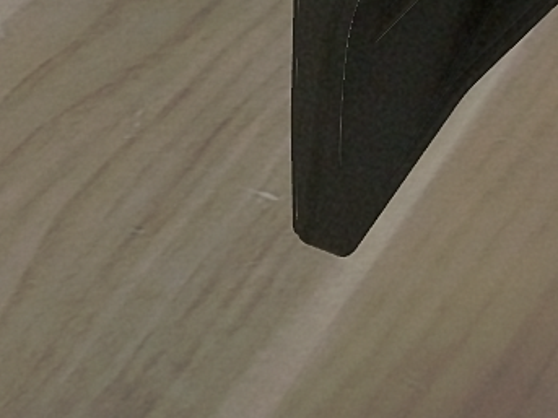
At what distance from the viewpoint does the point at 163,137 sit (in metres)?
0.902

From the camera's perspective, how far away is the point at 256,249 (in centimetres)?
85.1

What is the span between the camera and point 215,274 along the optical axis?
2.757 feet

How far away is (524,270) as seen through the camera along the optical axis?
843 millimetres

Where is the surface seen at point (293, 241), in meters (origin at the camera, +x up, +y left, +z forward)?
(-0.006, -0.003, 0.855)

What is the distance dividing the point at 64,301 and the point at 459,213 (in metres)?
0.084

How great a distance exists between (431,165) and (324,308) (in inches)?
2.84

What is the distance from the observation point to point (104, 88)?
3.039ft

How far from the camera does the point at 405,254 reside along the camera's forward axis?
850 mm

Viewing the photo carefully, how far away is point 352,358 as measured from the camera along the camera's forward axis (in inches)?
31.76

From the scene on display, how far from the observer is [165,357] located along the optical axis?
0.807m

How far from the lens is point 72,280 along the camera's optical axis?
0.837 m

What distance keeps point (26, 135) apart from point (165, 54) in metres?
0.053

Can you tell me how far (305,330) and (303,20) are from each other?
231 millimetres

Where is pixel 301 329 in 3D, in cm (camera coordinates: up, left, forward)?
(-2.1, -0.4, 81.8)

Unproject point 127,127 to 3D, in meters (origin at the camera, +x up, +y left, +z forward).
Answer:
(0.016, 0.030, 0.907)
